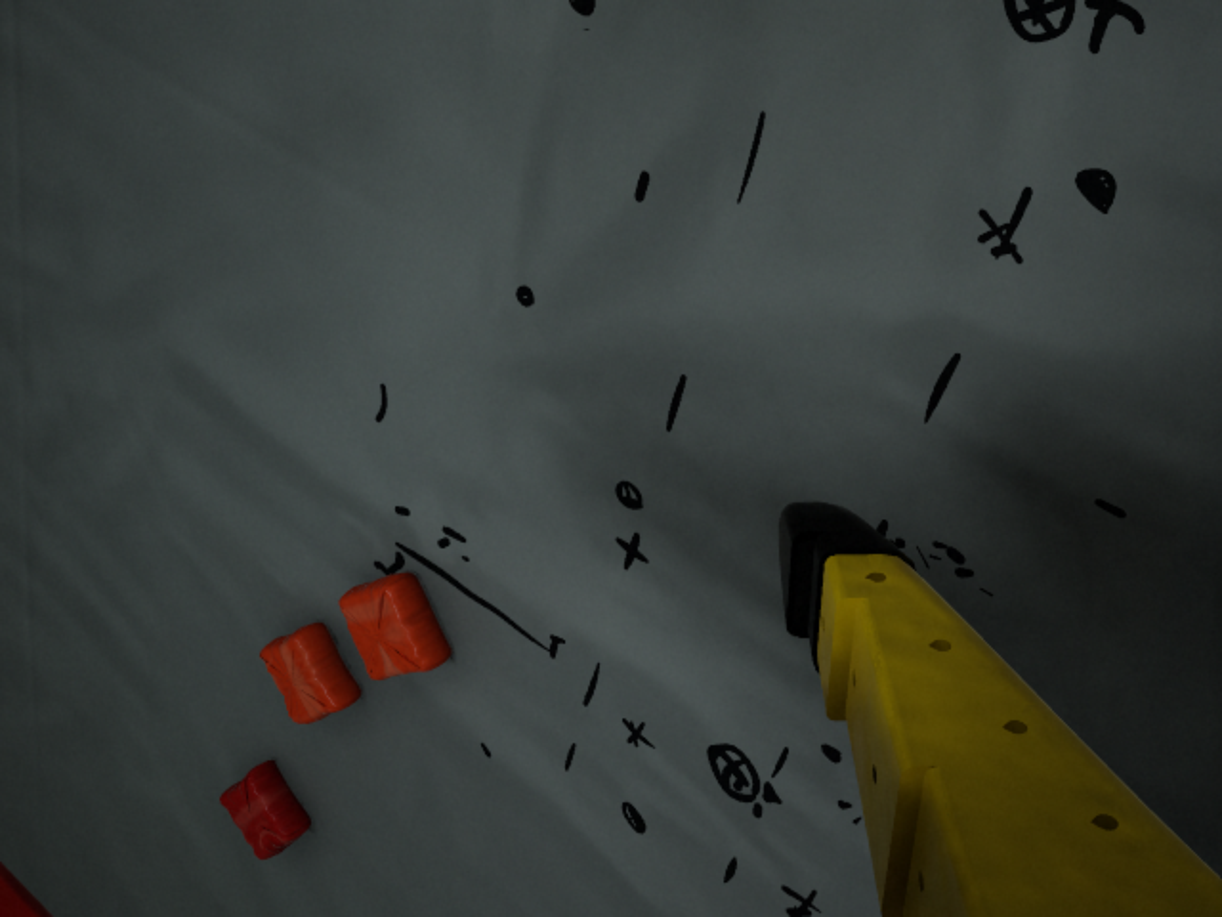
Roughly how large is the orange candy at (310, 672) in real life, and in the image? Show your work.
Real size ~ 2.0 cm
Edge pixels: (291, 634), (330, 713)
Apparent size = sqrt((330 - 291)**2 + (713 - 634)**2) = 88 px
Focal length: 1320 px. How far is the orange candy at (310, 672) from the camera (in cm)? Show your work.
Depth = focal length * real size / apparent size = 1320 * 2.0 / 88 = 30.0 cm
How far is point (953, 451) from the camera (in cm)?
18.6
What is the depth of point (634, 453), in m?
0.224
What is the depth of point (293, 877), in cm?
35.3
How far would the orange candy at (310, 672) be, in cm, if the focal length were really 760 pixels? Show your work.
Depth = focal length * real size / apparent size = 760 * 2.0 / 88 = 17.3 cm
